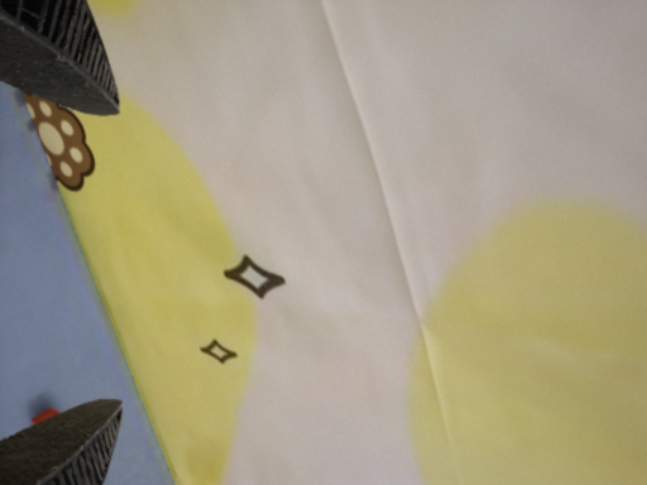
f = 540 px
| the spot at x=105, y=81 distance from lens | 159 mm |
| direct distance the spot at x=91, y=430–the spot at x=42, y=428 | 15 mm |
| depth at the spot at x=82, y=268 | 392 mm |
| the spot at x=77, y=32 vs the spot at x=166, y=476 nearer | the spot at x=77, y=32 |
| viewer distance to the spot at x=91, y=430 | 149 mm |
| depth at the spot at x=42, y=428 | 151 mm |
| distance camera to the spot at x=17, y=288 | 360 mm |
